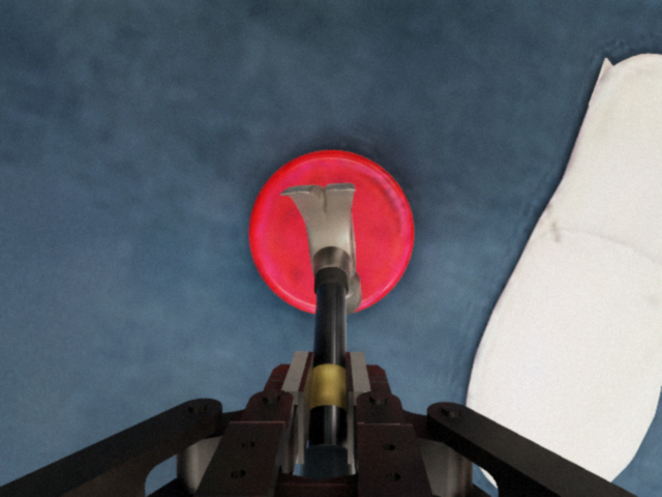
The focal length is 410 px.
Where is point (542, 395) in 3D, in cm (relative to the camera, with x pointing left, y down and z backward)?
(-12.1, 8.4, -23.7)

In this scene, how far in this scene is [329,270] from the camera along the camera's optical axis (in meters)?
0.175

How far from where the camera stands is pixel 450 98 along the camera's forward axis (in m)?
0.249

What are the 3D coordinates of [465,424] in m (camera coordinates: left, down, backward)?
(-0.032, 0.042, -0.100)

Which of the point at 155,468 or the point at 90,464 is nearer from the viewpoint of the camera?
the point at 90,464

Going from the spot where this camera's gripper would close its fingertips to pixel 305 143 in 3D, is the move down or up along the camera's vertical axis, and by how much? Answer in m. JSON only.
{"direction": "up", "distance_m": 0.113}

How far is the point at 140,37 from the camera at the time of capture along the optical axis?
25.3 centimetres

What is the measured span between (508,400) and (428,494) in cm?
19.7

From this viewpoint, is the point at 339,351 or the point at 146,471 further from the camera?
the point at 339,351

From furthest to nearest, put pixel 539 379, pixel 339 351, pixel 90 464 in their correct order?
pixel 539 379 → pixel 339 351 → pixel 90 464

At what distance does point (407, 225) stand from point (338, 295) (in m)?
0.084

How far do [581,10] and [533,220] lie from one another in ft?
0.416

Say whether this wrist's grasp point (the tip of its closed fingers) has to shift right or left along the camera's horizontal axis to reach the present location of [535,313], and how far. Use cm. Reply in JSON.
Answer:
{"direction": "right", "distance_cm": 11.8}

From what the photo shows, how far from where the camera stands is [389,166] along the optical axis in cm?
25.0

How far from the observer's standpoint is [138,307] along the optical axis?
0.838 feet

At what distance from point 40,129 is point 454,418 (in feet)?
0.931

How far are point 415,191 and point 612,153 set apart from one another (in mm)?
114

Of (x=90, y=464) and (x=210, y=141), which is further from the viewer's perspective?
(x=210, y=141)

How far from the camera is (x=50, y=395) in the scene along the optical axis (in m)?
0.257

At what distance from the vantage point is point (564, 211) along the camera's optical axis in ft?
0.789

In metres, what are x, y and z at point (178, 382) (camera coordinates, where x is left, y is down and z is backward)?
(0.094, 0.082, -0.255)

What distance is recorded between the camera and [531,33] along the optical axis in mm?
247

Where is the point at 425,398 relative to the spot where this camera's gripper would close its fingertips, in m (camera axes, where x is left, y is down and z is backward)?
(-0.058, 0.041, -0.101)

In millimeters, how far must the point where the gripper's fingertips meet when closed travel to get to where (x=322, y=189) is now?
73

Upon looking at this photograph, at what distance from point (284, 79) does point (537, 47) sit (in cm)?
15.2

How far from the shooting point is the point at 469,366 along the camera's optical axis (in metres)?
0.250

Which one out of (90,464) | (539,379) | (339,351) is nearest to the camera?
(90,464)
